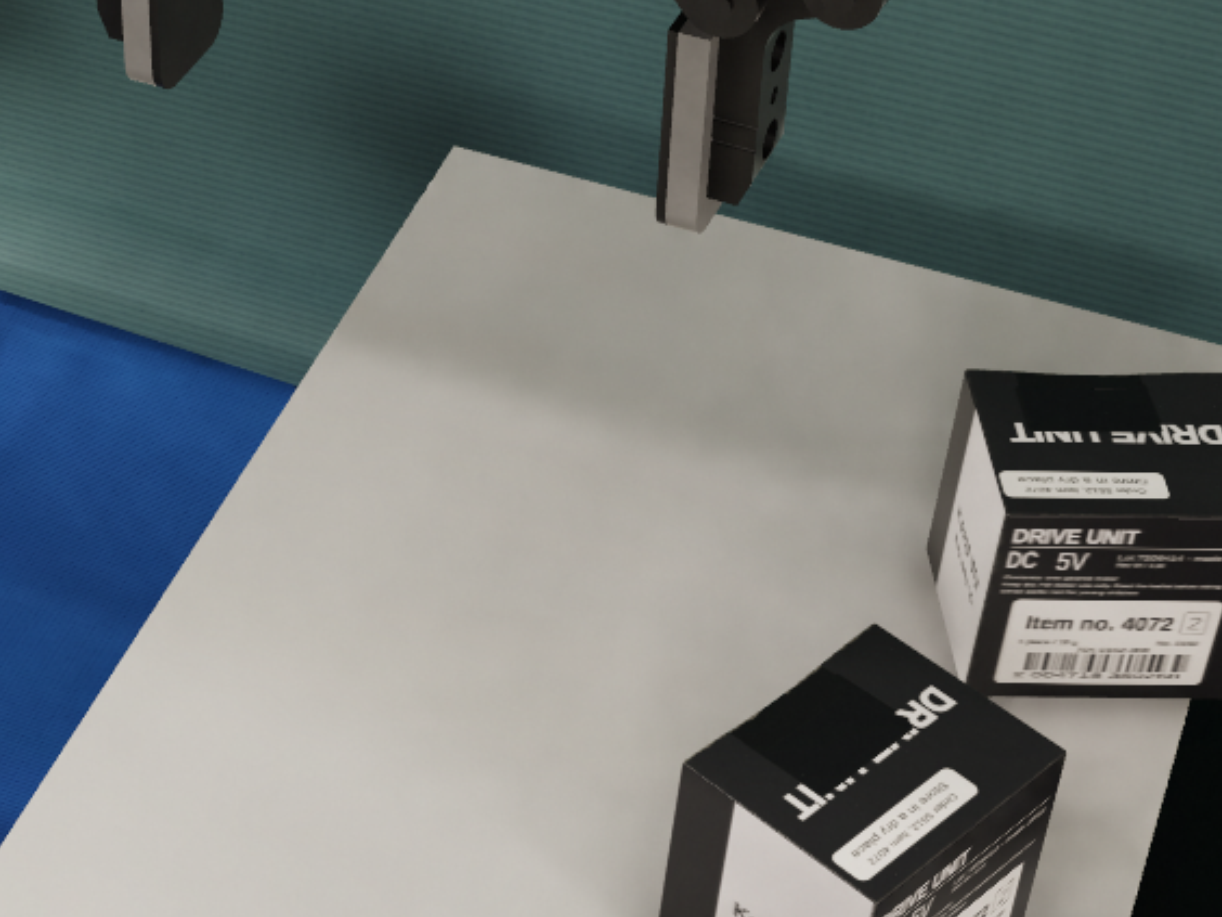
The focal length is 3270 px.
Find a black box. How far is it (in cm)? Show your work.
Pixel: (1106, 538)
Edge pixels: (1100, 698), (1106, 375)
Size in pixels = √((1106 - 1100)² + (698 - 375)²) = 323 px
Physical size ≈ 7.0 cm
Depth = focal length × physical size / size in pixels = 3270 × 7.0 / 323 = 70.9 cm
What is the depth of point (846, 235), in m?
0.97
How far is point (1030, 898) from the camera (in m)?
0.66
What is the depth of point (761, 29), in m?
0.47
